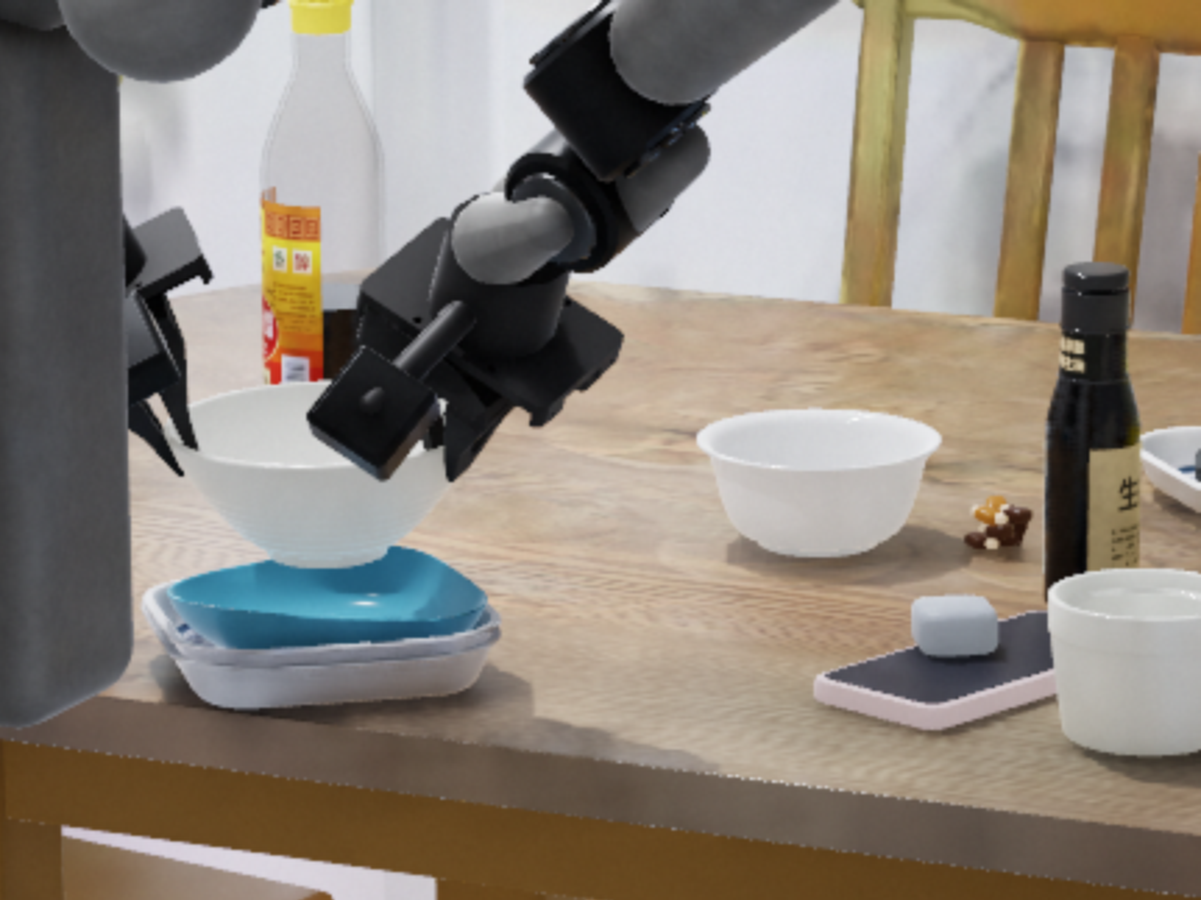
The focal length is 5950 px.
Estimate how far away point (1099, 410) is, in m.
2.730
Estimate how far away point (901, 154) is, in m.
4.067
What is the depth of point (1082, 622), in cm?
253.3
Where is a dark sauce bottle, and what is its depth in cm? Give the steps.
Location: (1099, 500)
Edges: (1045, 432), (1139, 434)
Size in the image = √((1139 - 1045)² + (434 - 432)²) = 94 px
Real size ≈ 4.3 cm
Distance from the camera = focal length · real size / size in the image = 5950 · 4.3 / 94 = 272.2 cm
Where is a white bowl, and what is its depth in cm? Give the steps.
Location: (798, 491)
Edges: (716, 483), (919, 483)
Size in the image = 919 - 716 = 203 px
Real size ≈ 9.8 cm
Distance from the camera = focal length · real size / size in the image = 5950 · 9.8 / 203 = 287.2 cm
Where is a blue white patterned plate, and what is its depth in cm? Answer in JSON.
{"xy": [324, 678], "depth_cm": 262.3}
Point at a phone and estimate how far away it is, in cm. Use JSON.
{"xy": [934, 678], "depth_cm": 262.6}
